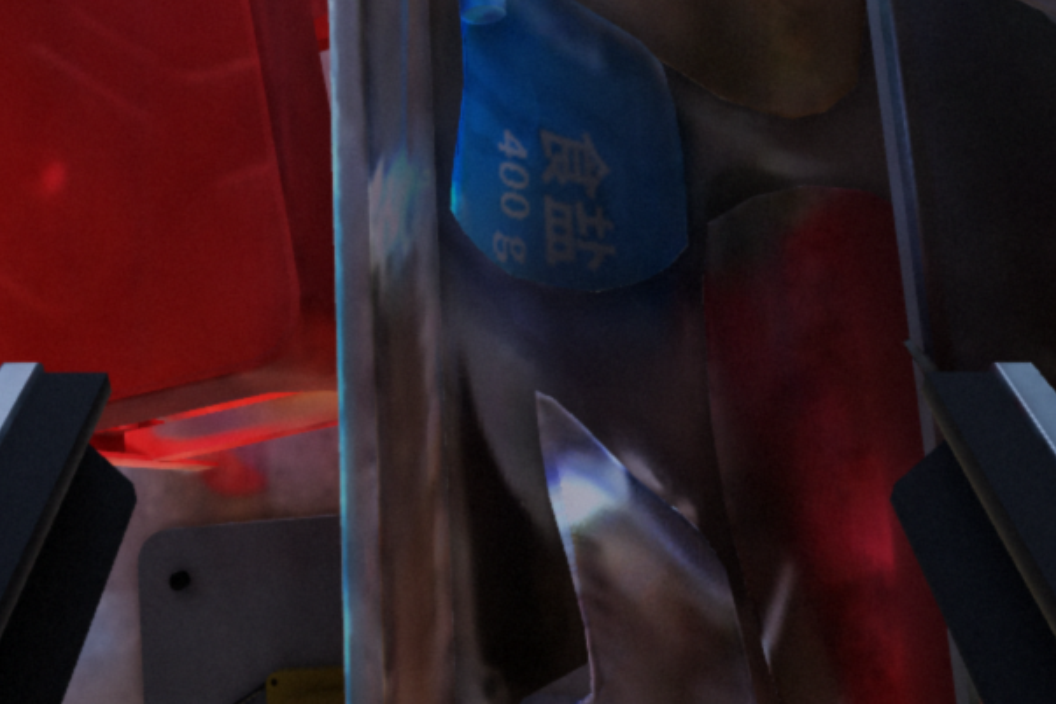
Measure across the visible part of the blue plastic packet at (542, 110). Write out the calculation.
Real span ≈ 8.0 cm
Edges: (460, 110), (675, 110)
Span in pixels = 675 − 460 = 215 px
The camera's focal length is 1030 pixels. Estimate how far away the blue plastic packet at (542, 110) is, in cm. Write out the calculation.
Depth = focal length × real span / span in pixels = 1030 × 8.0 / 215 = 38.3 cm
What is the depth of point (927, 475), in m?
0.120
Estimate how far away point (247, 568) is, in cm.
92.6
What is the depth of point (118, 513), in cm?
12.0
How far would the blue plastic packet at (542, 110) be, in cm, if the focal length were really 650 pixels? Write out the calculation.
Depth = focal length × real span / span in pixels = 650 × 8.0 / 215 = 24.2 cm
